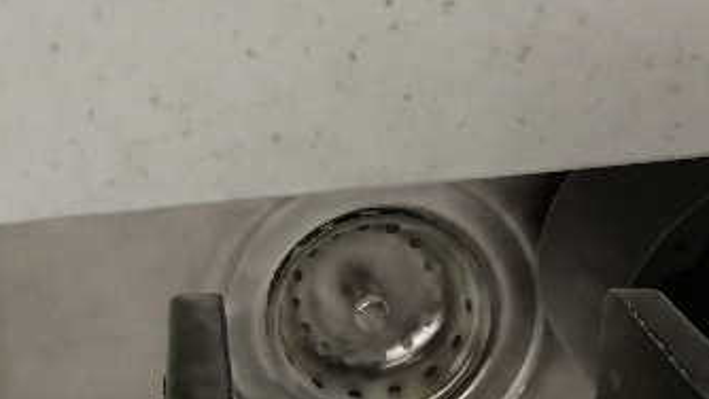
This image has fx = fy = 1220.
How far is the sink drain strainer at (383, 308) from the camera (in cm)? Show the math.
True size ≈ 8.1 cm
Edges: (297, 395), (456, 236)
Apparent size = sqrt((456 - 297)^2 + (395 - 236)^2) = 225 px
Depth = focal length * true size / apparent size = 1220 * 8.1 / 225 = 43.9 cm
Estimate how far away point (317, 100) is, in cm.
25.1
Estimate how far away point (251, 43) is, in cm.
24.7
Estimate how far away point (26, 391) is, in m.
0.429
